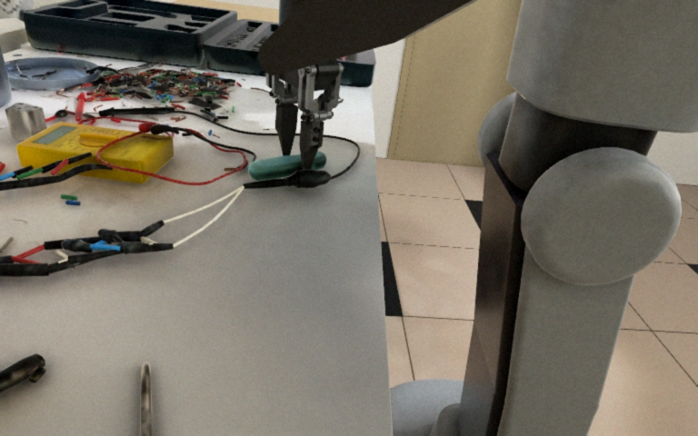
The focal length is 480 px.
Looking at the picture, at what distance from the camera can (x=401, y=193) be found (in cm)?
248.9

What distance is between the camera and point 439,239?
212.9 cm

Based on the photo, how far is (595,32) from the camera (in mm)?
410

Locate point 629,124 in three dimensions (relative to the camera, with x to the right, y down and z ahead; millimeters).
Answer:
(264, -88, 447)

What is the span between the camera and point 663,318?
181.2 cm

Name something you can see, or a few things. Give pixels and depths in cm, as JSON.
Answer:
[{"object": "black test probe", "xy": [139, 111], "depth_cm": 63.6}, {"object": "screwdriver shaft", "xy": [147, 417], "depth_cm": 24.9}, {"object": "silver-grey block", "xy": [22, 127], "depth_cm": 52.7}]

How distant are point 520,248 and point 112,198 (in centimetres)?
42.7

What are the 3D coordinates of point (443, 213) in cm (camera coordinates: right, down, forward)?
(46.5, -2.5, 234.9)

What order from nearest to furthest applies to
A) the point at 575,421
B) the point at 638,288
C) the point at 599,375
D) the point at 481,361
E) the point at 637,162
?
the point at 637,162 < the point at 599,375 < the point at 575,421 < the point at 481,361 < the point at 638,288

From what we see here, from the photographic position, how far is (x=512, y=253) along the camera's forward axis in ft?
1.772

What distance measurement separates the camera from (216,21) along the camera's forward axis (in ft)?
3.188

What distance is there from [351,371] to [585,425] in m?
0.498

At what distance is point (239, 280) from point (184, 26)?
0.799 meters

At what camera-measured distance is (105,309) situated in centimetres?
32.4

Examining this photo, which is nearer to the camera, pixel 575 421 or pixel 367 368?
pixel 367 368

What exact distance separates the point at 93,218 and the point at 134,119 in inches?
10.03

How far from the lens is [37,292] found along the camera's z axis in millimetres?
330

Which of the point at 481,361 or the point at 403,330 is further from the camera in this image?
the point at 403,330
